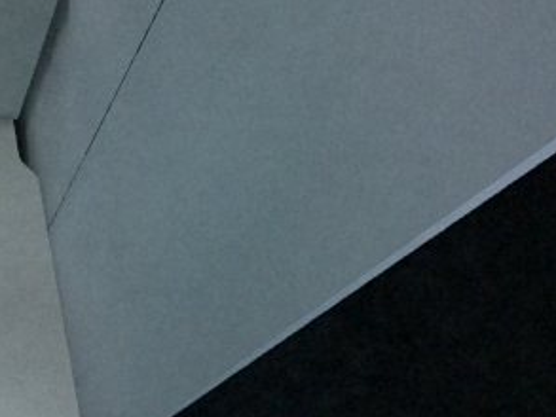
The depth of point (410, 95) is 44cm.
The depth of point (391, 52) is 45cm.
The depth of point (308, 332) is 228cm.
